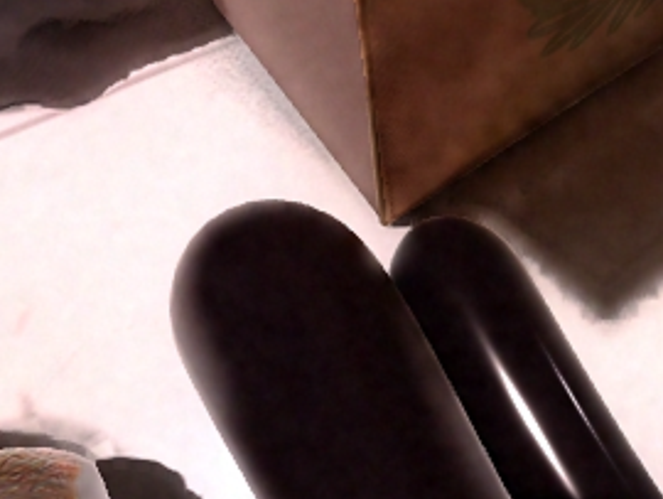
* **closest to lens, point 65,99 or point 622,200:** point 622,200
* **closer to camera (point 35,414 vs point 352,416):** point 352,416
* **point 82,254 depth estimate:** 30 cm
